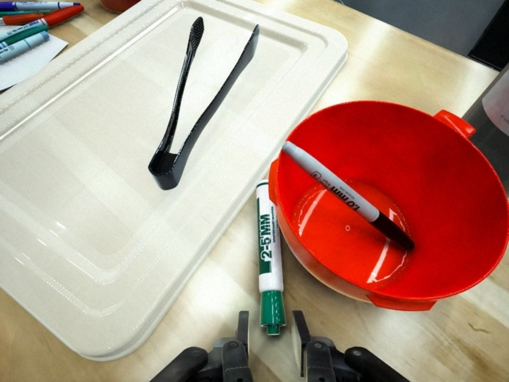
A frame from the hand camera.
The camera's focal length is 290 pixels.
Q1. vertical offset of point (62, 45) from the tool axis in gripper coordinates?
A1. up 25.8 cm

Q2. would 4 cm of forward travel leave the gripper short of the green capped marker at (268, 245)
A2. no

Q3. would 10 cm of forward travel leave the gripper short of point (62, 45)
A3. yes

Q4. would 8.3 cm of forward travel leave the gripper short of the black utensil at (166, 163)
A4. no

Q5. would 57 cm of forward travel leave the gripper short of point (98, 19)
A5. no

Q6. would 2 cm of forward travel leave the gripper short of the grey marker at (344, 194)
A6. no

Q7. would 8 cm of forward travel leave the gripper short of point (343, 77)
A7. yes

